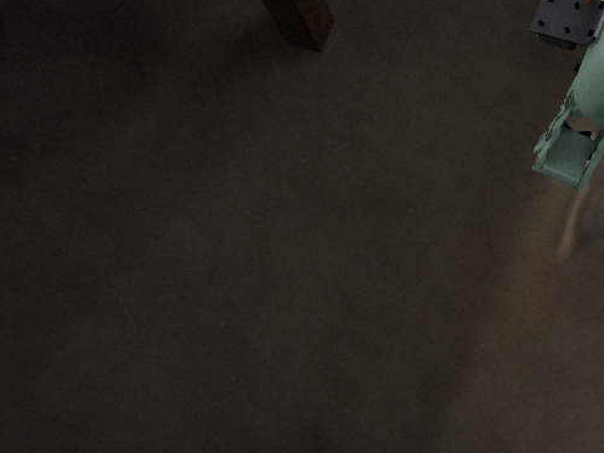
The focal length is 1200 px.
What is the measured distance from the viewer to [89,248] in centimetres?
178.7

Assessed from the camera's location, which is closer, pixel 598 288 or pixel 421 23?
pixel 598 288

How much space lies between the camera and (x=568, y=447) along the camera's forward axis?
4.991 ft

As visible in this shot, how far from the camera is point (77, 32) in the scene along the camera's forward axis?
6.281 ft

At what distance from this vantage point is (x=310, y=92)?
1777 millimetres

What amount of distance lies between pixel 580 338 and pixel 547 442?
0.144 m

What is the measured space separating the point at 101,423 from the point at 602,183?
76.9 centimetres

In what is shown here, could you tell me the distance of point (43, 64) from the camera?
1911 mm

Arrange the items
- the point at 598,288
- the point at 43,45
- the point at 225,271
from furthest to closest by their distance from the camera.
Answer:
the point at 43,45 → the point at 225,271 → the point at 598,288

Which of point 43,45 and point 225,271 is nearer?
point 225,271

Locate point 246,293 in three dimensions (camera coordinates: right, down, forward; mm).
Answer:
(-78, 94, 1702)

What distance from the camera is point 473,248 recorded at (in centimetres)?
163.7

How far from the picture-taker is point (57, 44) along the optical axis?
6.287 ft

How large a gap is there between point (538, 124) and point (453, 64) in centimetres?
15.8

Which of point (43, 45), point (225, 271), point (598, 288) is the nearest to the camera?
point (598, 288)

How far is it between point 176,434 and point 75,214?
376 millimetres

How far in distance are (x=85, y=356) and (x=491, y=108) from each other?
2.224 ft

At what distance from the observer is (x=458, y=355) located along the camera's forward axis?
5.235 feet

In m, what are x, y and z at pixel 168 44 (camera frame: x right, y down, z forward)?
(-0.205, -0.281, 1.865)

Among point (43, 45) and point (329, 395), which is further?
point (43, 45)

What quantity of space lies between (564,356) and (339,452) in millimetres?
324

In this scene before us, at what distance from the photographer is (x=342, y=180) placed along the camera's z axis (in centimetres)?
171.9

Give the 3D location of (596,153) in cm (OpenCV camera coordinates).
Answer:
(17.5, -4.4, 70.7)
